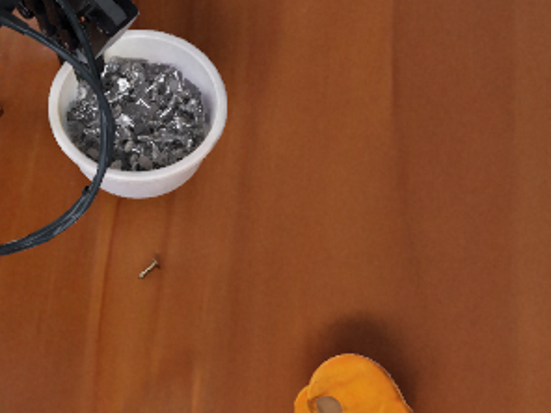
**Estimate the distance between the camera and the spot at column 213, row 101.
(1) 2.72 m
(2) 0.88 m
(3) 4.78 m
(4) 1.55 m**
(4) 1.55 m

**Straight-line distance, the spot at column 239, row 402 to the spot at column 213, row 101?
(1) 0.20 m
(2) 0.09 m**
(1) 0.20 m

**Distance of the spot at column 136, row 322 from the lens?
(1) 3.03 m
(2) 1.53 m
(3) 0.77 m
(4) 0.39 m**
(2) 1.53 m

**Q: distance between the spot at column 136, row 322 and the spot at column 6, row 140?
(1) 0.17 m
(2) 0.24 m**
(1) 0.17 m

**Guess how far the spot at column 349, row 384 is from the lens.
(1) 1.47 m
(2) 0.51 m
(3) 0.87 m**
(1) 1.47 m

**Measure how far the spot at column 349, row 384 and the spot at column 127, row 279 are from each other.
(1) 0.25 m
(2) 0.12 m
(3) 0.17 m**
(3) 0.17 m

